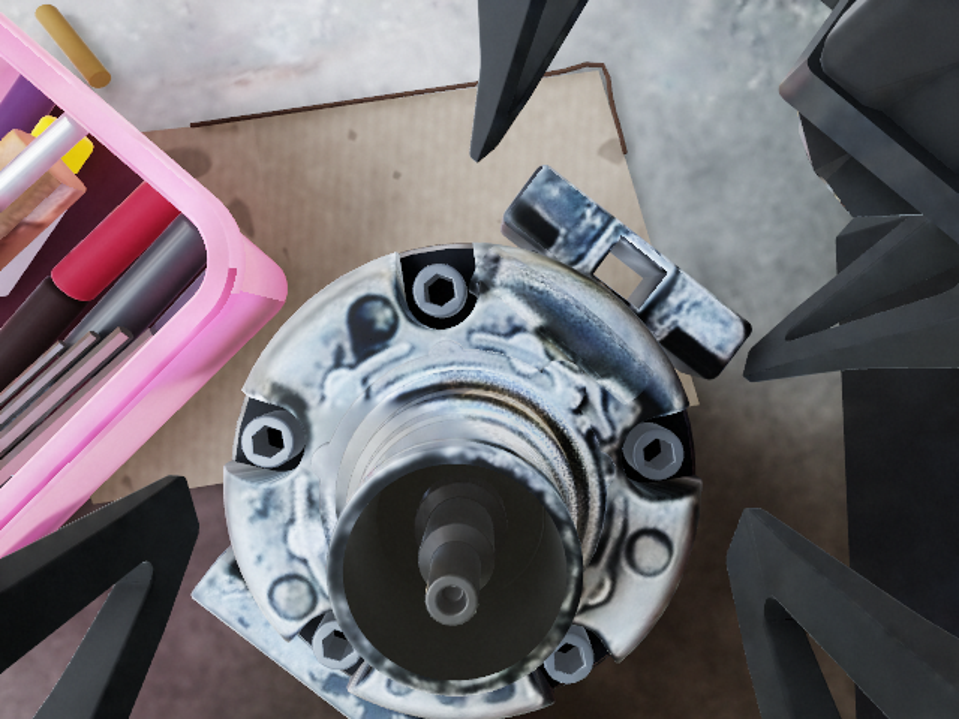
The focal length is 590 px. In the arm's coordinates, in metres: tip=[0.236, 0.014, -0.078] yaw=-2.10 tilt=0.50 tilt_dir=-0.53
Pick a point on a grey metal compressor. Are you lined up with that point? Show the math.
Grey metal compressor: at (394, 427)
Where the gripper would land: (465, 498)
Offset right in the picture ≈ -0.016 m
Offset up in the picture ≈ 0.014 m
Picture right, in the arm's axes = (cos(yaw), sin(yaw)) = (cos(-2.10), sin(-2.10)) = (-0.505, -0.863)
Picture up, in the arm's axes = (-sin(yaw), cos(yaw)) = (0.863, -0.505)
Move = offset right * picture right + offset up * picture up = -0.016 * (-0.505, -0.863) + 0.014 * (0.863, -0.505) = (0.020, 0.007) m
Target = tip + move = (0.236, 0.014) + (0.020, 0.007) = (0.256, 0.021) m
Distance to move = sqrt(0.020^2 + 0.007^2) = 0.021 m
Lined up (within 0.02 m)? 0.021 >= 0.02, so no
